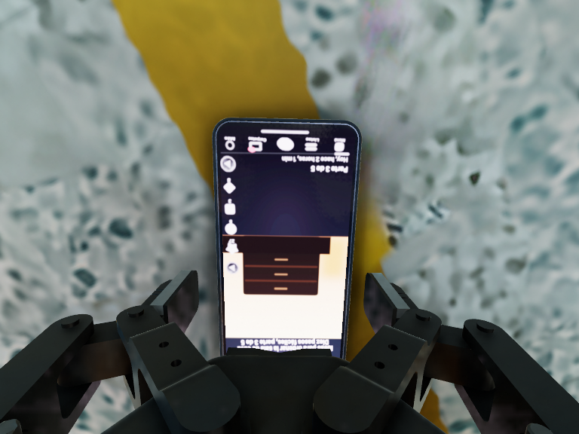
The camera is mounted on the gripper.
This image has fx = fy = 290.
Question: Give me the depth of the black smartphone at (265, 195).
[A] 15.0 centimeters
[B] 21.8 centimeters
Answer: A

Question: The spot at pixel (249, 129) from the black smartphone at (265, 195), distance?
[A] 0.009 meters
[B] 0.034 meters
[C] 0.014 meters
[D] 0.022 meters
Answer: B

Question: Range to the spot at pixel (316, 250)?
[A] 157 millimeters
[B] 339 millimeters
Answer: A

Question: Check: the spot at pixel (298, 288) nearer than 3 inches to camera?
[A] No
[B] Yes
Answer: A

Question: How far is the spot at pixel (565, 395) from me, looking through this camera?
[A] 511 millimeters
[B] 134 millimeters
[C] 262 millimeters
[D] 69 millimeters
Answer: D

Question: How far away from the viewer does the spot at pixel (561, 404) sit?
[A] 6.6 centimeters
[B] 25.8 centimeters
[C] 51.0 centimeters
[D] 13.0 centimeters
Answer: A

